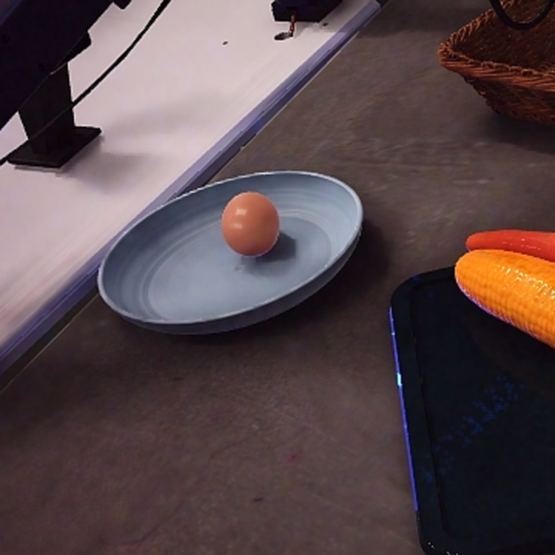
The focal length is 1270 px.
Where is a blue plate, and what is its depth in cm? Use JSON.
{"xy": [210, 292], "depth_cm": 91.4}
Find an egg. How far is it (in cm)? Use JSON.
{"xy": [261, 227], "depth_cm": 91.5}
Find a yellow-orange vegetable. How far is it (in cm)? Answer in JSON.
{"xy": [518, 302], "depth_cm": 76.4}
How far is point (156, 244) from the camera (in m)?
0.976
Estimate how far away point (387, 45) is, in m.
1.230
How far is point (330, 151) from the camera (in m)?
1.068
